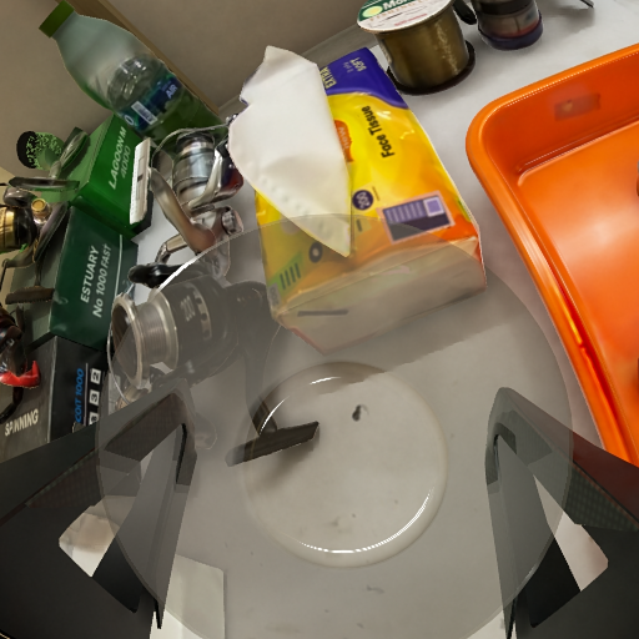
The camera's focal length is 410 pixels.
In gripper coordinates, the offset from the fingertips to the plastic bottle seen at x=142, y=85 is 0.167 metres left, 0.092 metres up and 0.241 metres forward.
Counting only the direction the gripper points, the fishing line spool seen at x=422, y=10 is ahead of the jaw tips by 0.216 metres.
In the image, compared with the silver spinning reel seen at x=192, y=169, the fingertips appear lower.
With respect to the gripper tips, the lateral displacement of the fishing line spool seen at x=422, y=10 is 0.049 metres right.
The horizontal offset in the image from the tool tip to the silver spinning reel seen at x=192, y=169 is 0.117 metres left.
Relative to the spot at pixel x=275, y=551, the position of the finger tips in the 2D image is higher.
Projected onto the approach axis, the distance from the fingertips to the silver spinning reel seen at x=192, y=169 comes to 0.214 metres.
